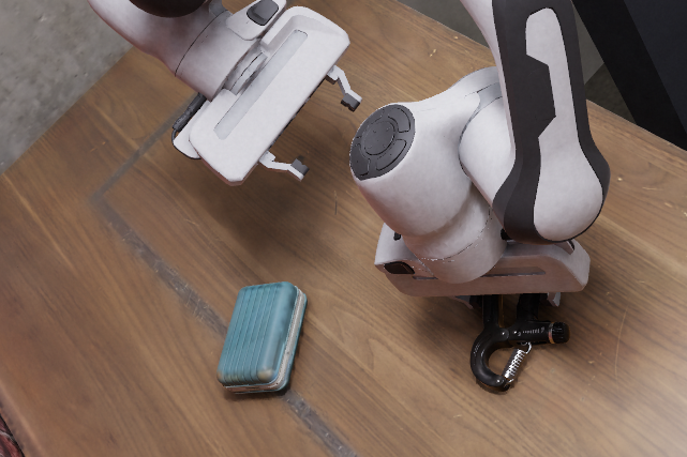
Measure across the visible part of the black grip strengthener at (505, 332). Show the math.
True size ≈ 8.9 cm
Opposite edges: (469, 362), (538, 307)
Apparent size = √((538 − 469)² + (362 − 307)²) = 88 px
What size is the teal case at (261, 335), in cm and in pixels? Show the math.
True size ≈ 12.2 cm
Opposite edges: (249, 392), (274, 282)
Apparent size = √((274 − 249)² + (392 − 282)²) = 113 px
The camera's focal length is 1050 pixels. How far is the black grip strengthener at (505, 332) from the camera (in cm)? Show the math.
Depth = focal length × true size ÷ apparent size = 1050 × 8.9 ÷ 88 = 106.2 cm
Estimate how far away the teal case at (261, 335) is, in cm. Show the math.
Depth = focal length × true size ÷ apparent size = 1050 × 12.2 ÷ 113 = 113.4 cm
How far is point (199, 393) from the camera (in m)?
1.195
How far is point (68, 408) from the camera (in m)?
1.269
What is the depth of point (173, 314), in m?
1.288
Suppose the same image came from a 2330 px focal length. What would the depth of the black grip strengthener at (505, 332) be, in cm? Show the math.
Depth = focal length × true size ÷ apparent size = 2330 × 8.9 ÷ 88 = 235.6 cm
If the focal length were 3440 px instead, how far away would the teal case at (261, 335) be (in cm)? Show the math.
Depth = focal length × true size ÷ apparent size = 3440 × 12.2 ÷ 113 = 371.4 cm
